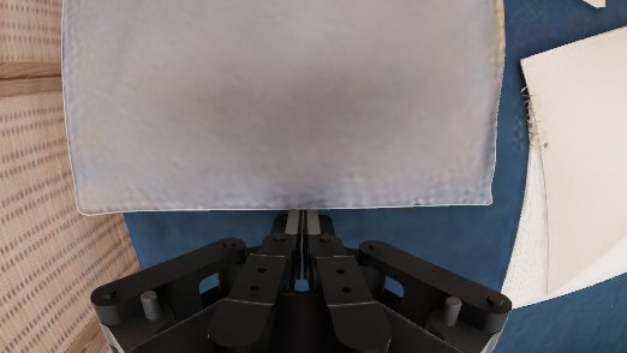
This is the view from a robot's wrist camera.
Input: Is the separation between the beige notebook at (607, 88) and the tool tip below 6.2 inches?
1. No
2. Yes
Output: 1
